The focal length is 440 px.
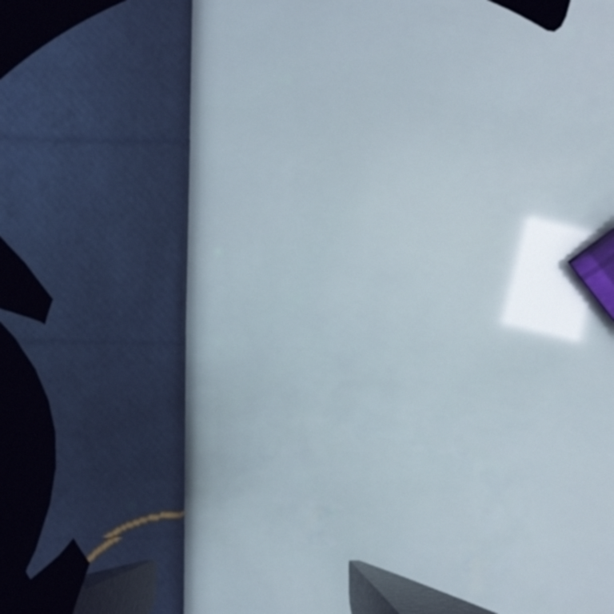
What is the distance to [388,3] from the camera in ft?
0.621

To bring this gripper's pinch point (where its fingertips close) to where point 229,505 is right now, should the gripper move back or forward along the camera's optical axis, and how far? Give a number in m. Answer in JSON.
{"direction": "forward", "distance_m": 0.077}

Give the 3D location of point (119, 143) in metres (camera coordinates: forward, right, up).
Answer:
(0.185, -0.079, 0.068)

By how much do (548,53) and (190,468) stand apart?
23.5cm

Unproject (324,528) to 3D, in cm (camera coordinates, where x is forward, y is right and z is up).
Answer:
(18.8, 0.8, -9.5)

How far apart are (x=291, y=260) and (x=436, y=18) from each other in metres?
0.121

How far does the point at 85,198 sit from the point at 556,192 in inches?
7.83

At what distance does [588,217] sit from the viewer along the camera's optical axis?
0.189 meters

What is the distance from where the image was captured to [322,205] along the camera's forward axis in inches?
7.44

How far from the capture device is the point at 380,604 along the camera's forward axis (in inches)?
3.03

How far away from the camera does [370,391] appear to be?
7.43 inches

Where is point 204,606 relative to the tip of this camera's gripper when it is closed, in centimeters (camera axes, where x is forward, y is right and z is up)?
(7.7, -3.0, -5.9)

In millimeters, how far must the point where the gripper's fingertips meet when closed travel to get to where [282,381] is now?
86

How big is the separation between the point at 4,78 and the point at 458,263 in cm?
20.6

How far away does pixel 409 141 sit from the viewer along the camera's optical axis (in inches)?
7.45

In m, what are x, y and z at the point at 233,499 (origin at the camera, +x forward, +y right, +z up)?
(0.188, -0.031, -0.082)

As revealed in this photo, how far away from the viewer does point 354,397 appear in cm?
18.9

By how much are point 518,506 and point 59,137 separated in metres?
0.249

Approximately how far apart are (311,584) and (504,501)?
0.294 ft

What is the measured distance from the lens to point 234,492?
0.188 m

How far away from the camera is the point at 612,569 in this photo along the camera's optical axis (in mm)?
189

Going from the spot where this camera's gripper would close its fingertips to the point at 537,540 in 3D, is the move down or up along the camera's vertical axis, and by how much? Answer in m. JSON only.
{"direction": "down", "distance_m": 0.031}
